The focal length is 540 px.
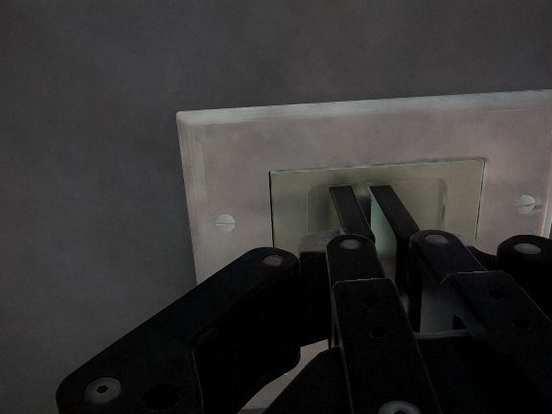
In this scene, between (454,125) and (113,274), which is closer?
(454,125)

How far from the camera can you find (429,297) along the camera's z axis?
0.12 metres

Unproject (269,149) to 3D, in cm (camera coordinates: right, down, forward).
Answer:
(-0.2, -1.8, 16.3)

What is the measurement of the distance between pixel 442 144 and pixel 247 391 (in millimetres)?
96

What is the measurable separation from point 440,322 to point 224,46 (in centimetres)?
9.7

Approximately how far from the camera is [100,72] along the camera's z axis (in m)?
0.16

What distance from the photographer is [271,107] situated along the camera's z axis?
16.2 centimetres

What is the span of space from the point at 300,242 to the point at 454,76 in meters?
0.07

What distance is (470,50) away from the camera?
16.0cm

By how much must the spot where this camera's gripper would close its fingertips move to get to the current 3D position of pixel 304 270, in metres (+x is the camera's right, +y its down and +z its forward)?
(-0.020, 0.012, -0.046)

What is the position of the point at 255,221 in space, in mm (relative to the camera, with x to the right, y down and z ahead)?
(-7, 5, 172)

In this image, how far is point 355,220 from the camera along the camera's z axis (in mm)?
143

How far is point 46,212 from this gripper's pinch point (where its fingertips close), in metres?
0.10

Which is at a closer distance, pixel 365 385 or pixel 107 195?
pixel 365 385

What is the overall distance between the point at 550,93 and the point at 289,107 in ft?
0.26

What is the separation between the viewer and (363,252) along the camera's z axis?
0.12m

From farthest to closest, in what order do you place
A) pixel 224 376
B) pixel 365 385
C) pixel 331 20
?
pixel 331 20, pixel 224 376, pixel 365 385

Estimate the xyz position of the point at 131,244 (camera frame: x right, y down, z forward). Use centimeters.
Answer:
(-4.9, 1.3, 18.0)

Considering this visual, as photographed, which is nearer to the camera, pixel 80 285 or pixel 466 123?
pixel 466 123

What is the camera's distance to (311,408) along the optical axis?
8.3 centimetres

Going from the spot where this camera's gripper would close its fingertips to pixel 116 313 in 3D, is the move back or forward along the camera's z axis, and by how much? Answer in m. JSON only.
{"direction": "forward", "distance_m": 0.019}

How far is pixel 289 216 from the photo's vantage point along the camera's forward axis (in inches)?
6.75

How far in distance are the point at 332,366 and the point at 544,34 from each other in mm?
124

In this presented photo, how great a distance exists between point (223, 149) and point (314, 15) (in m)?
0.05

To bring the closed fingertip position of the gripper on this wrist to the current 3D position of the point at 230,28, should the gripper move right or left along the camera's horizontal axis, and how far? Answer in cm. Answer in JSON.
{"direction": "left", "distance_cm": 3.9}

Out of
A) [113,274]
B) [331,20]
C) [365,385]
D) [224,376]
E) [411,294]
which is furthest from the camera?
[113,274]

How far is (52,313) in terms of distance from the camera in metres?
0.19
